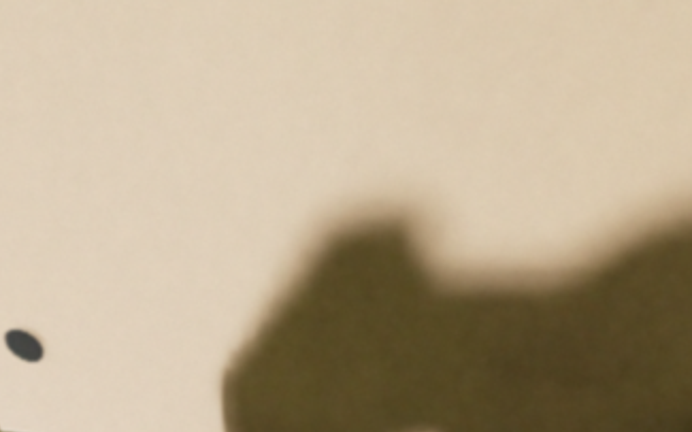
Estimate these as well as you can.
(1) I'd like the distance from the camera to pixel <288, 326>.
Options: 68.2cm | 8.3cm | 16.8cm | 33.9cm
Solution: 8.3cm
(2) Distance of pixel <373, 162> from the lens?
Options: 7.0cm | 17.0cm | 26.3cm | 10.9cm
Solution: 7.0cm
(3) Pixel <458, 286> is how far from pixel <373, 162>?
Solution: 1.8cm
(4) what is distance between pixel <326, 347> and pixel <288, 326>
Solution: 0.6cm
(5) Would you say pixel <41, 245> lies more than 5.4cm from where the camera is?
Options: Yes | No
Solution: Yes
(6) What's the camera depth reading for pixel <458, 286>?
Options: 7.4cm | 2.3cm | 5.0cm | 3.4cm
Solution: 7.4cm
